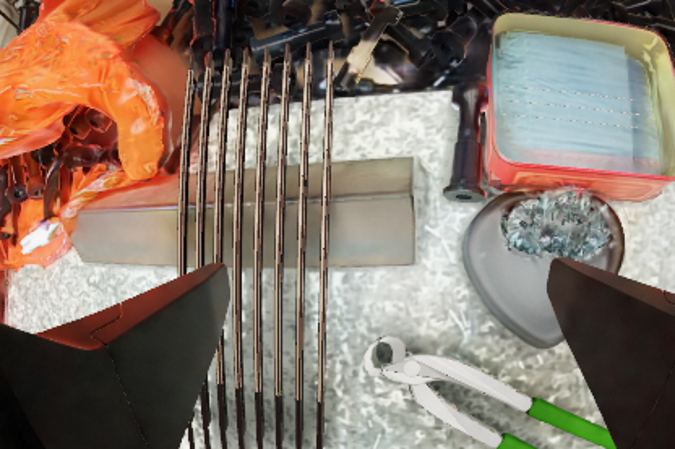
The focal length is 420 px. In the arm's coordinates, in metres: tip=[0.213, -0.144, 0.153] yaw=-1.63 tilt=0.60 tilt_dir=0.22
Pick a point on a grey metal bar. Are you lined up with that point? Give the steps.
Grey metal bar: pixel (370, 226)
Where the gripper would land if lowered vertically: (418, 296)
Gap right in the image ≈ -0.024 m
Gap up in the image ≈ 0.039 m
Image right, in the arm's axes = (cos(yaw), sin(yaw)) = (cos(-1.63), sin(-1.63)) = (-0.059, -0.998)
Image up, in the arm's axes = (-sin(yaw), cos(yaw)) = (0.998, -0.059)
Move = gap right × image right + gap up × image up = -0.024 × (-0.059, -0.998) + 0.039 × (0.998, -0.059) = (0.040, 0.022) m
New position = tip + move = (0.213, -0.144) + (0.040, 0.022) = (0.253, -0.122) m
Distance to move = √(0.040² + 0.022²) = 0.046 m
Lined up (within 0.02 m)? 0.046 ≥ 0.02, so no
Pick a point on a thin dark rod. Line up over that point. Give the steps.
Thin dark rod: pixel (258, 292)
Where the gripper would land if lowered vertically: (418, 296)
Gap right in the image ≈ -0.087 m
Gap up in the image ≈ 0.001 m
Image right, in the arm's axes = (cos(yaw), sin(yaw)) = (cos(-1.63), sin(-1.63)) = (-0.059, -0.998)
Image up, in the arm's axes = (-sin(yaw), cos(yaw)) = (0.998, -0.059)
Move = gap right × image right + gap up × image up = -0.087 × (-0.059, -0.998) + 0.001 × (0.998, -0.059) = (0.006, 0.087) m
New position = tip + move = (0.213, -0.144) + (0.006, 0.087) = (0.219, -0.057) m
Distance to move = √(0.006² + 0.087²) = 0.087 m
Lined up before moving (within 0.02 m)? 0.087 ≥ 0.02, so no
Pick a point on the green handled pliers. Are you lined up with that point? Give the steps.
Green handled pliers: pixel (461, 420)
Where the gripper would land if lowered vertically: (418, 296)
Gap right in the image ≈ 0.025 m
Gap up in the image ≈ -0.075 m
Image right, in the arm's axes = (cos(yaw), sin(yaw)) = (cos(-1.63), sin(-1.63)) = (-0.059, -0.998)
Image up, in the arm's axes = (-sin(yaw), cos(yaw)) = (0.998, -0.059)
Move = gap right × image right + gap up × image up = 0.025 × (-0.059, -0.998) + (-0.075) × (0.998, -0.059) = (-0.076, -0.021) m
New position = tip + move = (0.213, -0.144) + (-0.076, -0.021) = (0.137, -0.165) m
Distance to move = √((-0.076)² + (-0.021)²) = 0.079 m
Lined up (within 0.02 m)? 0.079 ≥ 0.02, so no
